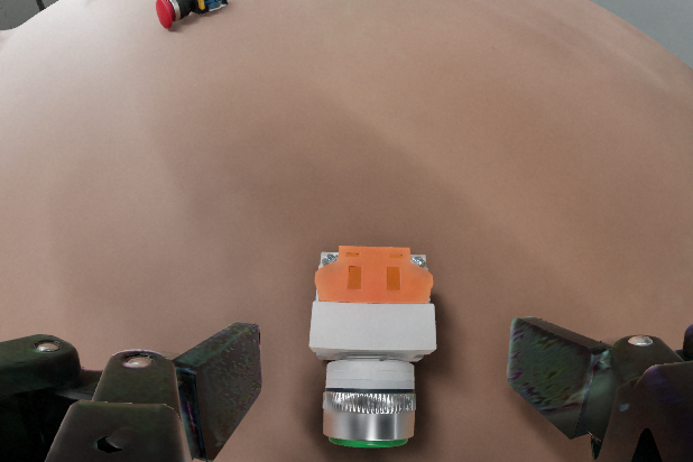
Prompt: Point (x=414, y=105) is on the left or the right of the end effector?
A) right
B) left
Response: A) right

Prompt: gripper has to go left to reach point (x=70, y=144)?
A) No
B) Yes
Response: B) Yes

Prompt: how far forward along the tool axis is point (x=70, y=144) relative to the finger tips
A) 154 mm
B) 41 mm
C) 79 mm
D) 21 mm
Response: C) 79 mm

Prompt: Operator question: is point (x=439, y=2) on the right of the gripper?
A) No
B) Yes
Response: B) Yes

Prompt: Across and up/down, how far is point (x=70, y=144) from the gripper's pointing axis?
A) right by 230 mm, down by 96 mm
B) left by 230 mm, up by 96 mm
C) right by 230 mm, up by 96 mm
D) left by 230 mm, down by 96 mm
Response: B) left by 230 mm, up by 96 mm

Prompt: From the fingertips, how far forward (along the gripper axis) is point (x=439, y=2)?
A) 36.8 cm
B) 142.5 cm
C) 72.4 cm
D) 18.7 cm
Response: D) 18.7 cm

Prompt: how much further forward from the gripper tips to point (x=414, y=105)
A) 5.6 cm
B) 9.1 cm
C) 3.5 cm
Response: B) 9.1 cm

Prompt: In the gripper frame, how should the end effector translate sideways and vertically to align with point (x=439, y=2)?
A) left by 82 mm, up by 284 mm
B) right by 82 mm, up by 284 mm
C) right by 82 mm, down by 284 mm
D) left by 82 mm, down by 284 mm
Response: B) right by 82 mm, up by 284 mm

